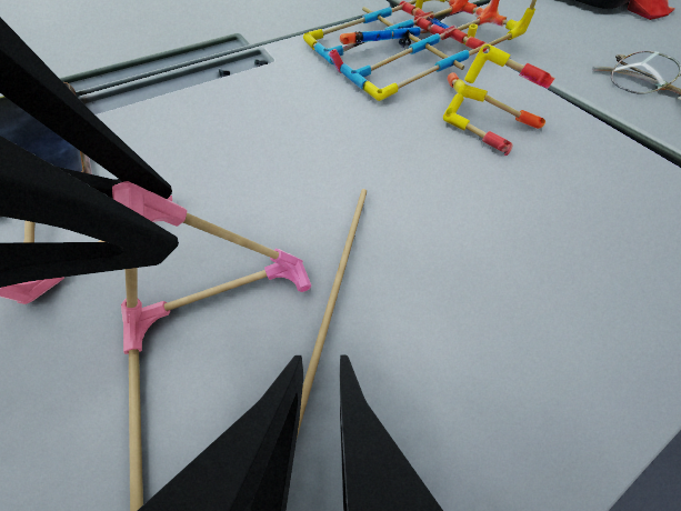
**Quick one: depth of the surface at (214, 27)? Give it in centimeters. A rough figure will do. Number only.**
38

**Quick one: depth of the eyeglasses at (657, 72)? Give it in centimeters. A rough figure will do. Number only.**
28

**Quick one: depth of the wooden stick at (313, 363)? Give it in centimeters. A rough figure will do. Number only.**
15

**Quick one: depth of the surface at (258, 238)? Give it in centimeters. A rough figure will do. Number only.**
20

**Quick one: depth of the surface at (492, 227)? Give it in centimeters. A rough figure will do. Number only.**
20

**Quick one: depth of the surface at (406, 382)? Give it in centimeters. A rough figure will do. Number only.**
15

